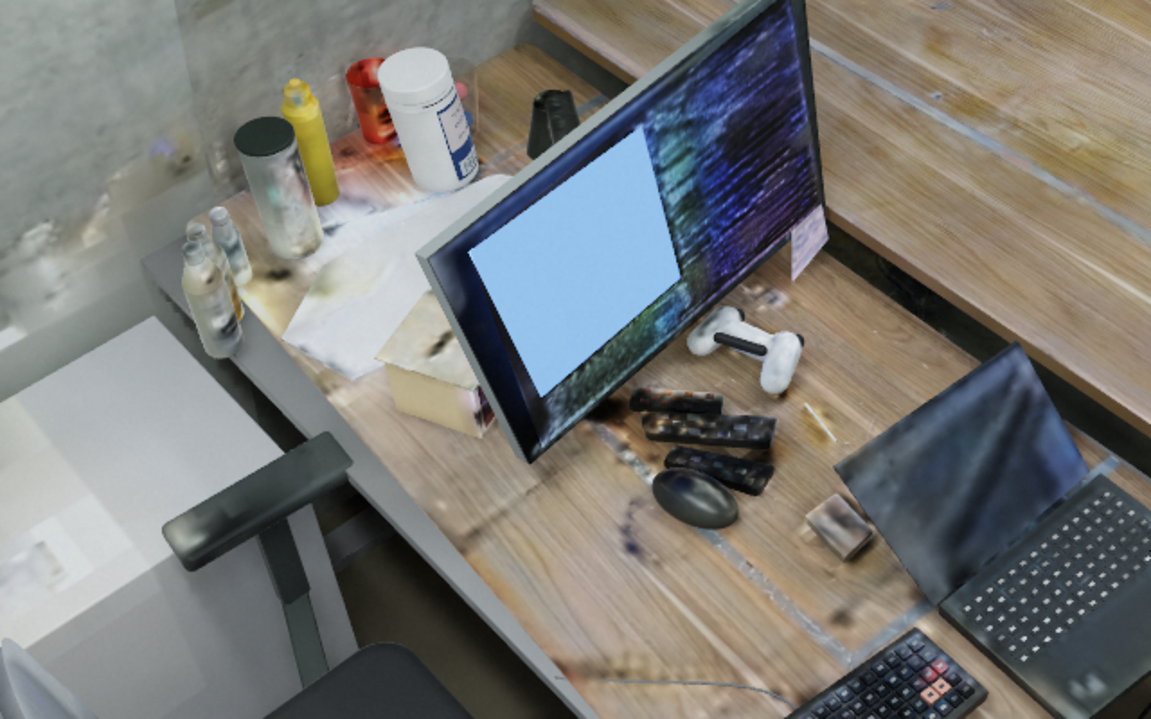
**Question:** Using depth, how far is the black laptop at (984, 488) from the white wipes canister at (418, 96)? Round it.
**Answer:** about 1.0m

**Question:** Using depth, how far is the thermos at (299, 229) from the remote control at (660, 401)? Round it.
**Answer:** about 0.6m

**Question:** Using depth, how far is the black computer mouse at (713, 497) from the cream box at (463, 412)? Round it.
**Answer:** about 0.4m

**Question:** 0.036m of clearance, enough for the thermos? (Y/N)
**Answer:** N

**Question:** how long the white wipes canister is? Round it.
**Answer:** about 0.2m

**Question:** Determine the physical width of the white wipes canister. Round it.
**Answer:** about 0.1m

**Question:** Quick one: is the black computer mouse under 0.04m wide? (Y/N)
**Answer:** N

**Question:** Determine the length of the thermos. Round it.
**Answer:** about 0.2m

